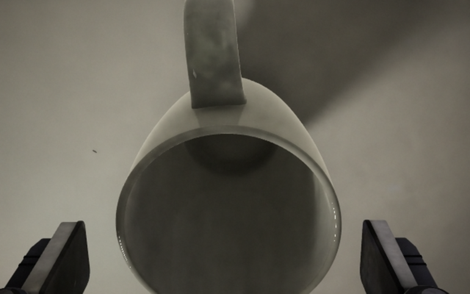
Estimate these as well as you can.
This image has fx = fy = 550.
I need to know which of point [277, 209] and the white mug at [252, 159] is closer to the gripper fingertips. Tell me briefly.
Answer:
It's point [277, 209].
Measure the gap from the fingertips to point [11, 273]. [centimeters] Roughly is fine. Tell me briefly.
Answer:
17 centimetres away.
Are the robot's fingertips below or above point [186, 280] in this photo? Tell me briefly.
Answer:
In the photo, the robot's fingertips are above point [186, 280].
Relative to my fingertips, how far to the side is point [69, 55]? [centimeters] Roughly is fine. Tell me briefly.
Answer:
Should be 7 centimetres to the left.
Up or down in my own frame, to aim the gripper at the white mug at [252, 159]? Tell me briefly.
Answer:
Shift down.
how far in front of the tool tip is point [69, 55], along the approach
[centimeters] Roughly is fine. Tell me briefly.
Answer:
9 centimetres in the pointing direction.
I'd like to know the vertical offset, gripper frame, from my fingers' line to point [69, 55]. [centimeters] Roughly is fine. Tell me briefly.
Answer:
Move 4 centimetres up.
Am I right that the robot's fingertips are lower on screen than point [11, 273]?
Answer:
No.
